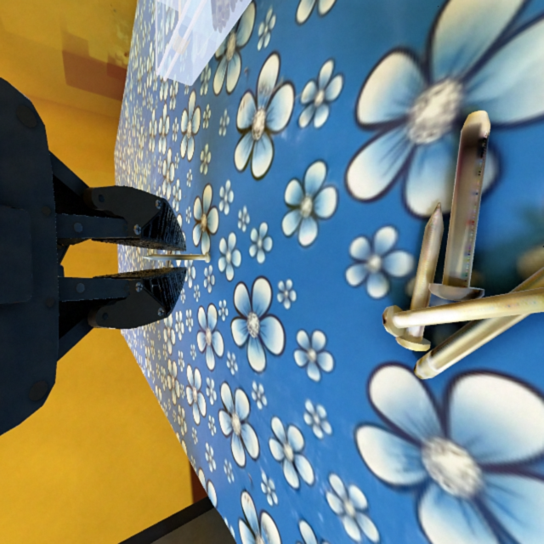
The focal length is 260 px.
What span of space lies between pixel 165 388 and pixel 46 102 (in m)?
0.994

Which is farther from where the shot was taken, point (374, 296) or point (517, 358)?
point (374, 296)

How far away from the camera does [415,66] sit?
7.8cm

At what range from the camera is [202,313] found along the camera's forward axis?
9.34 inches

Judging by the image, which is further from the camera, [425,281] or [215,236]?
[215,236]

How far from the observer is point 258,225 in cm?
15.3

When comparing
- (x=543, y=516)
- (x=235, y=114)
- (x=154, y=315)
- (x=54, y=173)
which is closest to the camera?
(x=543, y=516)

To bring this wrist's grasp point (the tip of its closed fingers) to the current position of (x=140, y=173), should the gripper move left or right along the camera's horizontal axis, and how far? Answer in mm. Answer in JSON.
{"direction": "left", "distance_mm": 184}

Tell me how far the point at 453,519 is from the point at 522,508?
0.020m

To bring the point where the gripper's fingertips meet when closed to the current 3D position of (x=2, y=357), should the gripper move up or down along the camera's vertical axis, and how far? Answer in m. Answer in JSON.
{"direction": "down", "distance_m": 0.029}

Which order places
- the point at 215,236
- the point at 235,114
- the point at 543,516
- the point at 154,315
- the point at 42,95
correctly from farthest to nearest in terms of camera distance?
the point at 42,95 → the point at 215,236 → the point at 235,114 → the point at 154,315 → the point at 543,516

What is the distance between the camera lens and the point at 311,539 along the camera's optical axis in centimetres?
12.3

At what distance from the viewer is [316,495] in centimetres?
11.9

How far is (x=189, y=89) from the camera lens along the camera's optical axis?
248 mm

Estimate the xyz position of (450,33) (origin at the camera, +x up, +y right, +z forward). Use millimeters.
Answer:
(64, 48, 70)

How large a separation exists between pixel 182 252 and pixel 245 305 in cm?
14.8

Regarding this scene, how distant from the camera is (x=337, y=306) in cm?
10.5

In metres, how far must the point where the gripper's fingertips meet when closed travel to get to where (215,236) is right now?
0.032

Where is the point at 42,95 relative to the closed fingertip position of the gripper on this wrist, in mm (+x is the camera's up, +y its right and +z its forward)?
(526, -629, 594)

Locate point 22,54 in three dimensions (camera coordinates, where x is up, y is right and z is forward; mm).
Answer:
(562, -646, 675)

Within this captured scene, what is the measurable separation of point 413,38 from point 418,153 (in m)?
0.034

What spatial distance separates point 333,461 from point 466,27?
0.151m

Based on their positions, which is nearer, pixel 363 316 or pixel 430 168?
pixel 430 168

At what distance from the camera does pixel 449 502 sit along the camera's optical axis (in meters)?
0.074

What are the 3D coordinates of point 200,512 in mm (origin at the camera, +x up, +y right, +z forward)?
(-268, -80, 291)

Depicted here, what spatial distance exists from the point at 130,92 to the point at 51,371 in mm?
725

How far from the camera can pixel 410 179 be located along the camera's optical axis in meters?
0.080
